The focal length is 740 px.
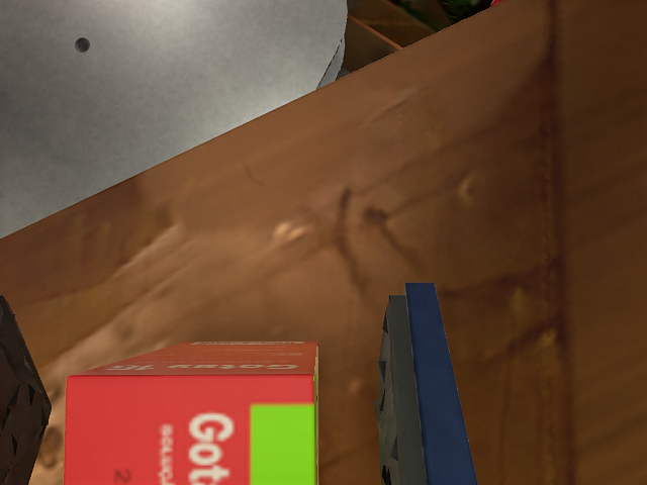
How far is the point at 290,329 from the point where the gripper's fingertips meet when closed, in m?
0.085

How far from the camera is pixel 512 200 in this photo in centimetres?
18.8

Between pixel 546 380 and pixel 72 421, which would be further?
pixel 546 380

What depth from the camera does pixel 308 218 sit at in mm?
188

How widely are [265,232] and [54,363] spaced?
6.2 centimetres

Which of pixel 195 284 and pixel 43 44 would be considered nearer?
pixel 195 284

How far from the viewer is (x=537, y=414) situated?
0.184 metres

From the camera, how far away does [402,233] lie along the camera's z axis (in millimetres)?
188

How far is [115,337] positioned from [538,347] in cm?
10.6

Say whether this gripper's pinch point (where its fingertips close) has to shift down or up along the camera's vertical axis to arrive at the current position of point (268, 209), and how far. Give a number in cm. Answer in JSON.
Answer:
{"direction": "up", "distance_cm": 2.4}

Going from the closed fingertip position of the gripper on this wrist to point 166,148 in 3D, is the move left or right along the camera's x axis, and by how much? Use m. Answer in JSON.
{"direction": "left", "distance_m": 0.115}

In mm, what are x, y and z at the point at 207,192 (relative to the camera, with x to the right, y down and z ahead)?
(-29, -13, 188)

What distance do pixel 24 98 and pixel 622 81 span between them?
0.545 m

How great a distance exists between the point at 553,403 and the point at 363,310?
2.07 inches

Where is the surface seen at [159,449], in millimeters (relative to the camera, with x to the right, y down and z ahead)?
(-21, 27, 97)

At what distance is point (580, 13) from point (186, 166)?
0.359 ft

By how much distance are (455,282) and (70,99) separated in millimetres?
514

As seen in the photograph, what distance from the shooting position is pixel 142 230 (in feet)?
0.615

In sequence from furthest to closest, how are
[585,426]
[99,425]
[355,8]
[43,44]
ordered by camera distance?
[355,8], [43,44], [585,426], [99,425]

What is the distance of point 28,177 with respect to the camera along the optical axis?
2.016ft

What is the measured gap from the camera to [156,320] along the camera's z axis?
0.186 meters

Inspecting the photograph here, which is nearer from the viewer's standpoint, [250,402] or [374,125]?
[250,402]

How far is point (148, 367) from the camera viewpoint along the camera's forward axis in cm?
10.9

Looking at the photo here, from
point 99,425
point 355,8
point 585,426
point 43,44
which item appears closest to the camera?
point 99,425

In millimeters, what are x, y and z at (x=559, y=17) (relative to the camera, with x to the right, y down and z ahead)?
(61, -58, 192)

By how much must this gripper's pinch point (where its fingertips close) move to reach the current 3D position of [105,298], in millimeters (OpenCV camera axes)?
(-39, -1, 85)

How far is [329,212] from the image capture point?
0.617ft
